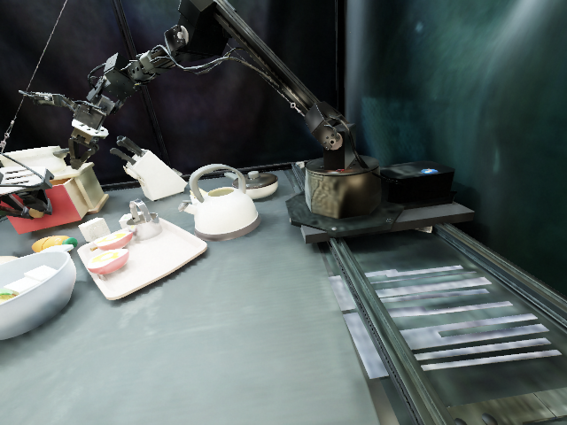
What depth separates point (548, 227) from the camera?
0.271 meters

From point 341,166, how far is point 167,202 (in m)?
0.493

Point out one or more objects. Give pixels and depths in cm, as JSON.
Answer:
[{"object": "white knife block", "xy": [152, 189], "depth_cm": 63.9}]

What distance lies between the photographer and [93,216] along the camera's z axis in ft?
1.968

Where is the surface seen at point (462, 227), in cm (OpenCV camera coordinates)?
(34.2, 3.0, 45.0)

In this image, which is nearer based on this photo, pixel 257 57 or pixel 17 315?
pixel 17 315

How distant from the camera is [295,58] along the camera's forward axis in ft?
2.348

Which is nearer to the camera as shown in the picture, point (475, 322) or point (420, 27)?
point (475, 322)

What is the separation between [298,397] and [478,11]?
588 millimetres

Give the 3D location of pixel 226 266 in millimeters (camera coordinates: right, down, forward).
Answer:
(-86, 81, 354)

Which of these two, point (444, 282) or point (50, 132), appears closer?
point (444, 282)

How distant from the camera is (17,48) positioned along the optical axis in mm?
645

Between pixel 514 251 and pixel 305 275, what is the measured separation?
0.290 m

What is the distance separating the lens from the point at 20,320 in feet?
0.846

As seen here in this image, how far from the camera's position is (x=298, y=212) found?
42.1cm

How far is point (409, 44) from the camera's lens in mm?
462

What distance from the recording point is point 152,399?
0.645ft

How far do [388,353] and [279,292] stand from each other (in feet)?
0.448
